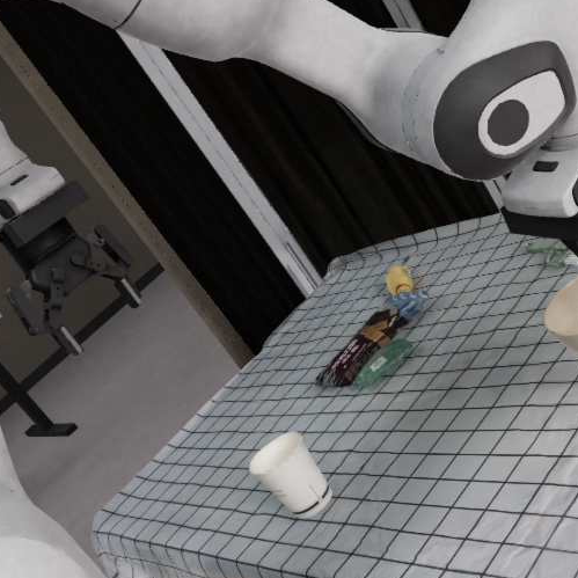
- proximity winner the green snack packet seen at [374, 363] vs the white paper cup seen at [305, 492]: white paper cup
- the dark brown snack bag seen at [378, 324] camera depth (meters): 1.36
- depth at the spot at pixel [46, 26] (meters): 2.04
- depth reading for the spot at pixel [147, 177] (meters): 2.19
